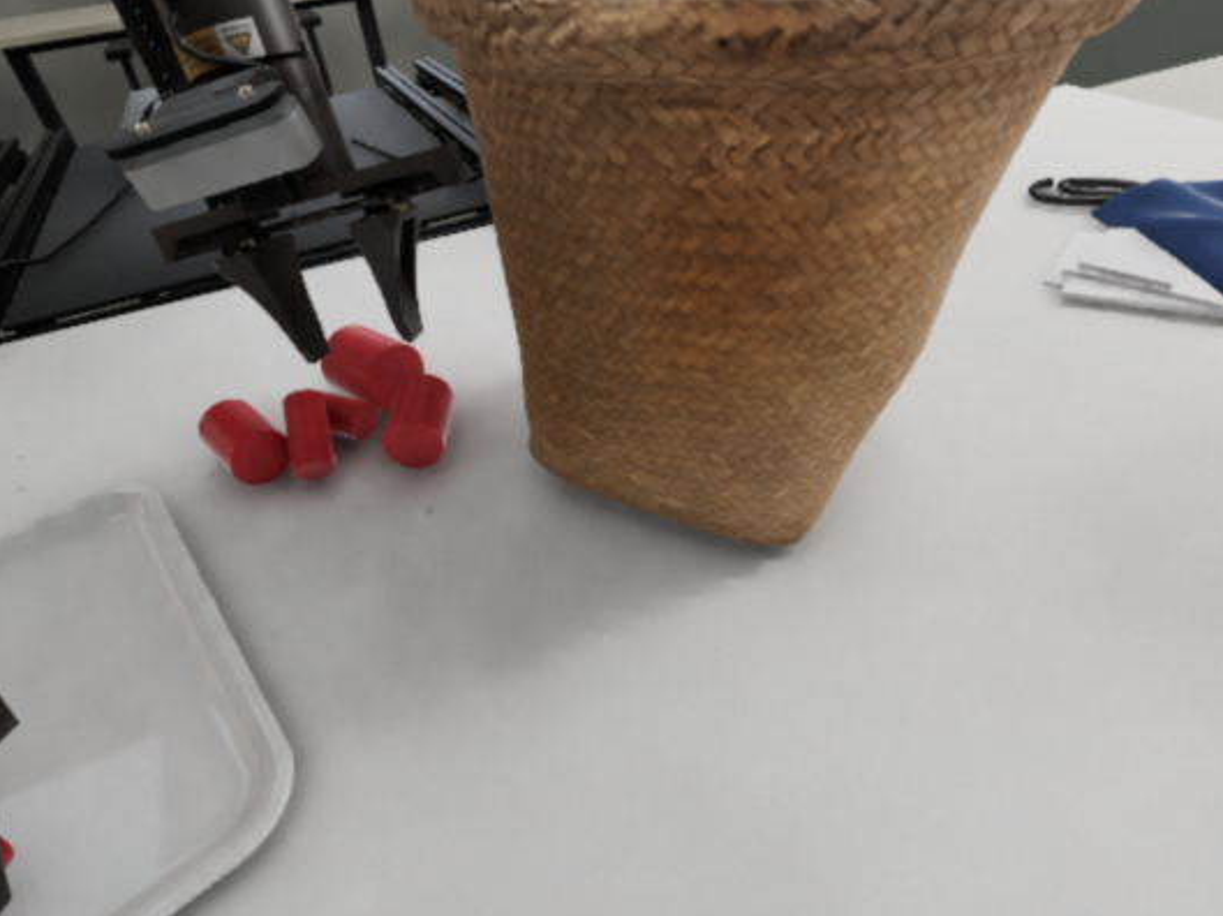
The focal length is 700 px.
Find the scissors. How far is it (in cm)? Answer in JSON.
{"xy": [1071, 195], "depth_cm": 61.8}
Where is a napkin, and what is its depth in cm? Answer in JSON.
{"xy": [1173, 269], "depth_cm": 49.3}
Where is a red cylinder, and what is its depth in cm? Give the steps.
Position in the image: (262, 447)
Opposite edges: (210, 407), (279, 476)
Size in pixels = √((279 − 210)² + (476 − 407)²) = 98 px
Actual size ≈ 5.9 cm
Depth = focal length × actual size ÷ size in pixels = 700 × 5.9 ÷ 98 = 42.1 cm
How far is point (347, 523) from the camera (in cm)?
38.7
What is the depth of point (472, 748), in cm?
28.2
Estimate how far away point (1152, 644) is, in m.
0.290
